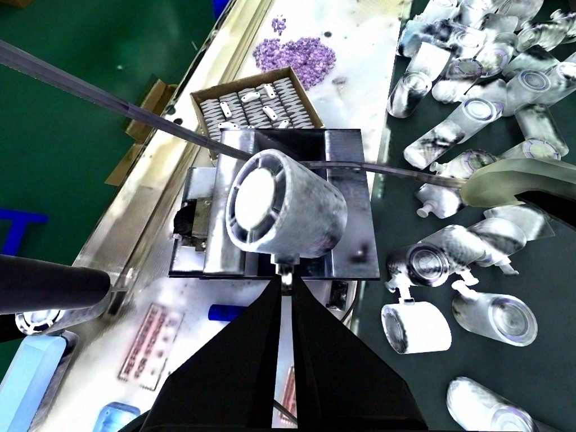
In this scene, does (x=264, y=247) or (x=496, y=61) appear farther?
(x=496, y=61)

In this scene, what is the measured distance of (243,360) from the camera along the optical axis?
4.4 centimetres

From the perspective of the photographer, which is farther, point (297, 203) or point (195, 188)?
point (195, 188)

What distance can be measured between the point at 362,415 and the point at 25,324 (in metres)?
0.344

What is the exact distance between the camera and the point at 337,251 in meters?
0.134

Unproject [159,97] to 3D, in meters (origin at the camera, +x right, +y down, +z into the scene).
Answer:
(-0.604, -0.556, 0.891)

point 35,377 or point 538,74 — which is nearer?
point 35,377

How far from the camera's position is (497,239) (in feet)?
0.797

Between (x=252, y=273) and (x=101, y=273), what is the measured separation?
5.12 inches

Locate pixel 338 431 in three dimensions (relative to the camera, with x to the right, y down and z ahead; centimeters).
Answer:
(0.9, 3.6, 3.2)

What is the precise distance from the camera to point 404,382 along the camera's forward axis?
40 mm

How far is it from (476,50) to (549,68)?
133 millimetres

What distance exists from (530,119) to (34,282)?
0.624m

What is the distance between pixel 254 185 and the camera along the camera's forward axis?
102mm

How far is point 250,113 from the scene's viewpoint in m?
0.289

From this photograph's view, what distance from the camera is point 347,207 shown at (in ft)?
0.473

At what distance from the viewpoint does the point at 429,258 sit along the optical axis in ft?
0.778
